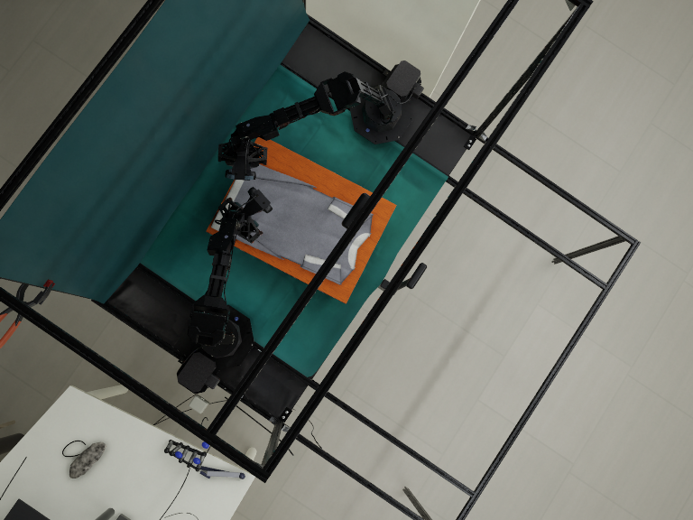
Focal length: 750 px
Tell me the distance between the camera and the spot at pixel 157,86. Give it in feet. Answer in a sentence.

The depth is 5.9 ft.

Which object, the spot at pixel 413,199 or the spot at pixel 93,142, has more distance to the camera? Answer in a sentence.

The spot at pixel 413,199 is further.

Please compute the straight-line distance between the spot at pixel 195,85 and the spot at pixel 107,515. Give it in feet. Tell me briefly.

Looks like 4.4 ft.

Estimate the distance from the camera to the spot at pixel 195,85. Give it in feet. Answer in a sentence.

That's 6.7 ft.

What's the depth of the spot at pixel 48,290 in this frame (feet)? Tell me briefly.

Looks like 6.3 ft.

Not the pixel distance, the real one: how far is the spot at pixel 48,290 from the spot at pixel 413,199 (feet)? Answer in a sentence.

I get 4.0 ft.

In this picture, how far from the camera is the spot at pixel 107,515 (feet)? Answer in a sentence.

It's roughly 7.7 ft from the lens.

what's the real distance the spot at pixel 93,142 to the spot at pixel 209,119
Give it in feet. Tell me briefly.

2.4 ft or so.

